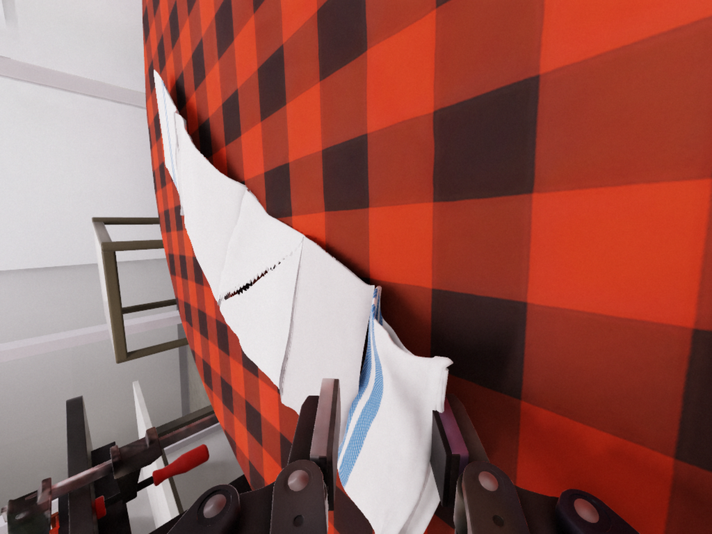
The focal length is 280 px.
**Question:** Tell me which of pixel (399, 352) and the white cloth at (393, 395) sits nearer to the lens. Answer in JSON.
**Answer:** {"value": "pixel (399, 352)"}

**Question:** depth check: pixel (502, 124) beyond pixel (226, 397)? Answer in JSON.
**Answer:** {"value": false}

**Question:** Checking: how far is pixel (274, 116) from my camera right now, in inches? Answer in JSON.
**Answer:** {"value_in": 8.7}

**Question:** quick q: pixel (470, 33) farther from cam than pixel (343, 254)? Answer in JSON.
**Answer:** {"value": false}

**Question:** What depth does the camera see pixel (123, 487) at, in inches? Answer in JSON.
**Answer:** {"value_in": 14.8}

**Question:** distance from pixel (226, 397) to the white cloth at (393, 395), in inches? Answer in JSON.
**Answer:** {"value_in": 12.9}

